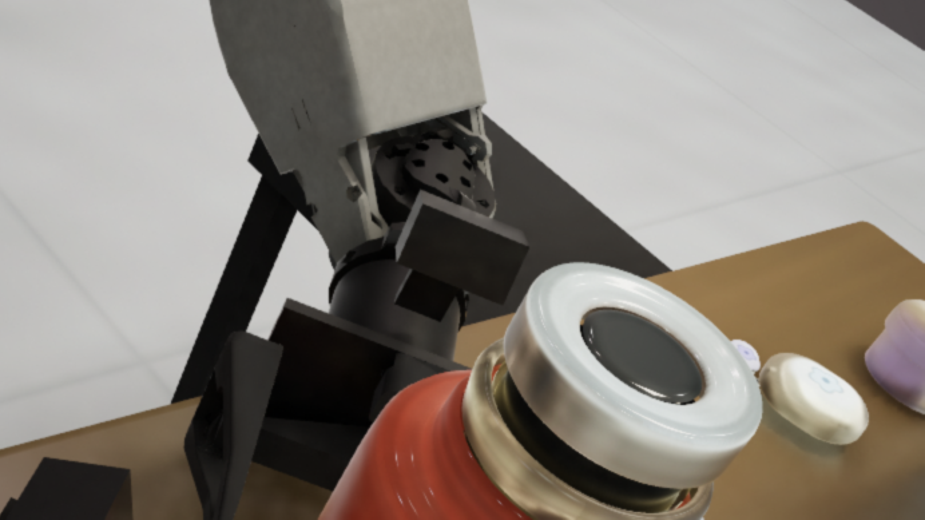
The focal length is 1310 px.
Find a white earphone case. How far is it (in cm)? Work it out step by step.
Pixel: (804, 391)
Endpoints: (764, 366), (863, 431)
Apparent span = sqrt((863 - 764)**2 + (431 - 366)**2) = 118 px
Real span ~ 6.5 cm
Depth = focal length * real span / apparent span = 1310 * 6.5 / 118 = 72.2 cm
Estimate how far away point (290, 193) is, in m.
0.959
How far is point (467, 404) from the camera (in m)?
0.261
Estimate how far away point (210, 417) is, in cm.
51.0
